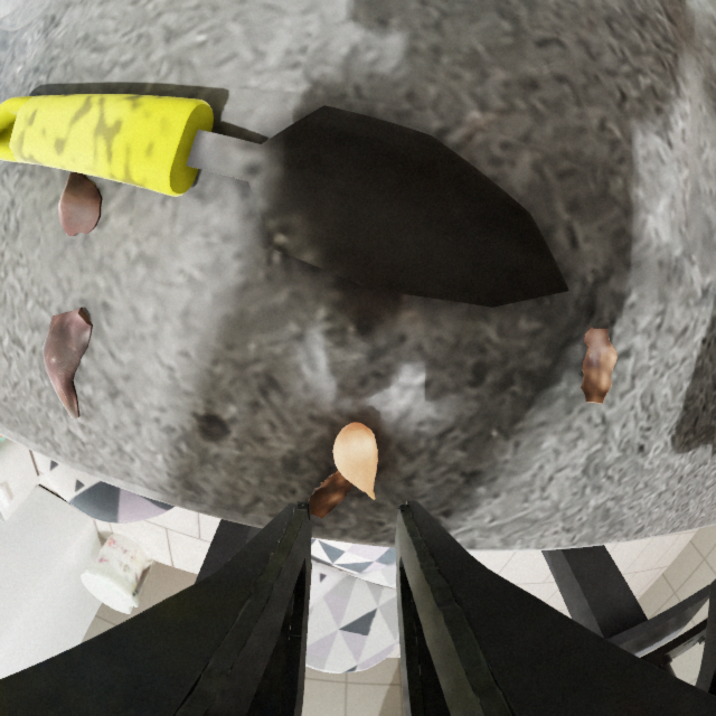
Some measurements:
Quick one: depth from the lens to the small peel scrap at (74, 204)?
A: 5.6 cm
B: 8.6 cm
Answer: B: 8.6 cm
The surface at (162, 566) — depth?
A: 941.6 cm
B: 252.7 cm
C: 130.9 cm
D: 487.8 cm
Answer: C: 130.9 cm
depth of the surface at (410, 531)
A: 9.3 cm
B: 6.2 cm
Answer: B: 6.2 cm
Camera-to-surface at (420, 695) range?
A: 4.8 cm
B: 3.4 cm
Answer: A: 4.8 cm
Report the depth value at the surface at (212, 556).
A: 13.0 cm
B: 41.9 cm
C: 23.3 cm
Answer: B: 41.9 cm
